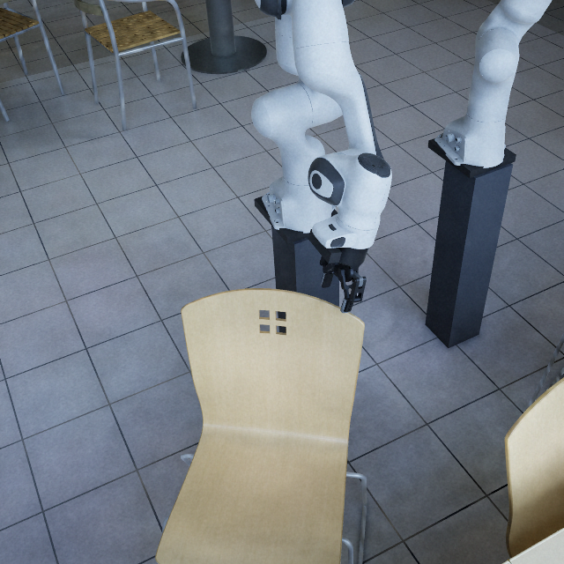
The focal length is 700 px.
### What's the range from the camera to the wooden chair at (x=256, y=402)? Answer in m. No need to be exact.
1.7 m

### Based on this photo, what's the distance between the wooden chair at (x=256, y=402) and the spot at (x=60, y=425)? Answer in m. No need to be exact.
0.9 m

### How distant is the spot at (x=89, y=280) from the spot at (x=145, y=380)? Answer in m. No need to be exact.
0.6 m

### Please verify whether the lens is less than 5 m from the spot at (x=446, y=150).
yes

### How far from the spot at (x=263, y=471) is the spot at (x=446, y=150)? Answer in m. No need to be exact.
1.1 m

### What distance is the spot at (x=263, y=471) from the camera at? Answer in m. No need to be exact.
1.7 m

